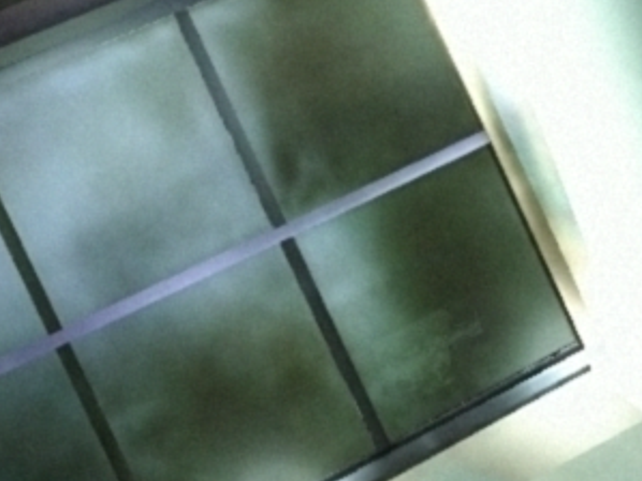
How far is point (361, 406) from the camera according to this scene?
202.8 cm

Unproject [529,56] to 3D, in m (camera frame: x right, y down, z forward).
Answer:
(0.343, -0.302, 2.091)

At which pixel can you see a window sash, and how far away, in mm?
[254, 170], 2016 mm

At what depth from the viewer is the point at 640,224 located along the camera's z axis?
216.8 cm

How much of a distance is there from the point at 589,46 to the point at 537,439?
2.218 ft

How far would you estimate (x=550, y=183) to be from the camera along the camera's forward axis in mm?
2141

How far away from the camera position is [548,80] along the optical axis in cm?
210.3

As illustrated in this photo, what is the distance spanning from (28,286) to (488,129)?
766 millimetres

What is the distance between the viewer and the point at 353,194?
2043 mm

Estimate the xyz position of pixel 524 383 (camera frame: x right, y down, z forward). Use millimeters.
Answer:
(333, 233, 2077)

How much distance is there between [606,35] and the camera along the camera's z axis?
6.962 ft

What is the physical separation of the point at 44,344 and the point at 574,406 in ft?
2.988

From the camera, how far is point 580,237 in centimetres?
214.6

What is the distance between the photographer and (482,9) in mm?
2089
